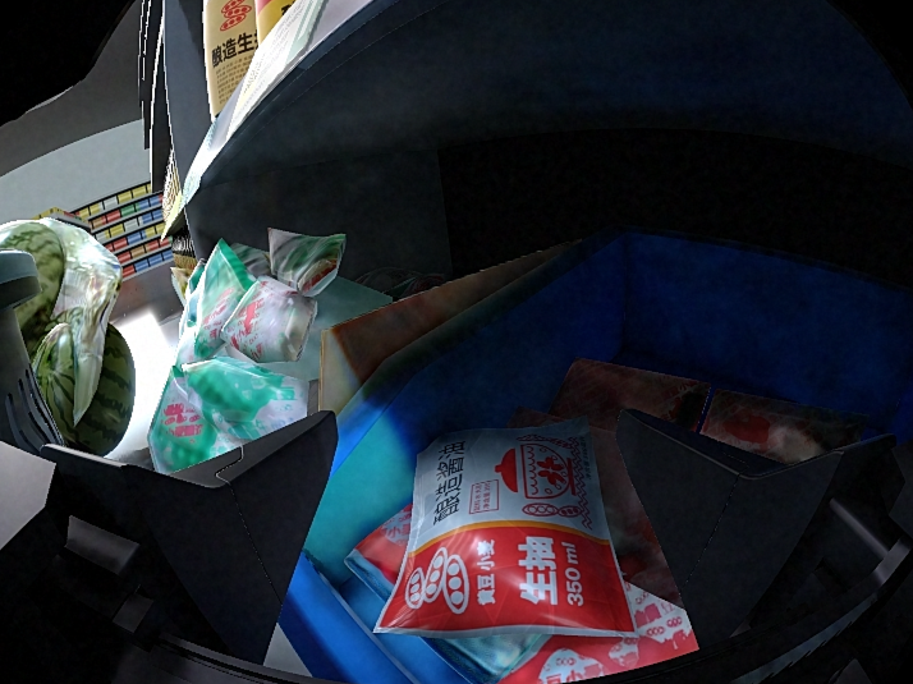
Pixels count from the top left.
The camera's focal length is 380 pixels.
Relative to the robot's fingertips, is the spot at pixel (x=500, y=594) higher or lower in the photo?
lower
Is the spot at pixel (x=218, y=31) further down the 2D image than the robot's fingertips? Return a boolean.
false
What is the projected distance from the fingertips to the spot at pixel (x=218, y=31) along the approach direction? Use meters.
about 0.176 meters
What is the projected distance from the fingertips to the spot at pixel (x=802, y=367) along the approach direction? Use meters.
about 0.156 meters
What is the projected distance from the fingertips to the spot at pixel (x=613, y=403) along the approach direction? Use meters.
about 0.153 meters
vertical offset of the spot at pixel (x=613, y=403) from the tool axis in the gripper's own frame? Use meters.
0.067 meters down
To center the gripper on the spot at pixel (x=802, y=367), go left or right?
right
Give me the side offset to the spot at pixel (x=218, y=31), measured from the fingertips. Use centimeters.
21.1 centimeters left
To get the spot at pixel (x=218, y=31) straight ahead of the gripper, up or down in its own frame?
up
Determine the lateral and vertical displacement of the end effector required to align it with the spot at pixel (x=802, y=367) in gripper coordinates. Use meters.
0.351 meters right / 0.039 meters down
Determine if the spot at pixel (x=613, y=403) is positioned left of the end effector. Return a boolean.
false
